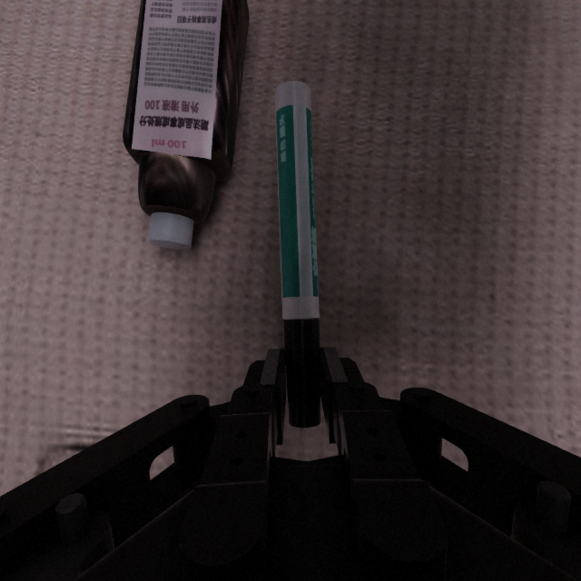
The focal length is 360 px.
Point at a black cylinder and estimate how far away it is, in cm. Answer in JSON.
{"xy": [296, 356], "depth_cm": 14.6}
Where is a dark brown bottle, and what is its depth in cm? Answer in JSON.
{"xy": [188, 46], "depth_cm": 19.1}
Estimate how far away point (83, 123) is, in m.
0.233
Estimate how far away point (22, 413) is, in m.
0.220
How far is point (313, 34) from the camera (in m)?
0.235
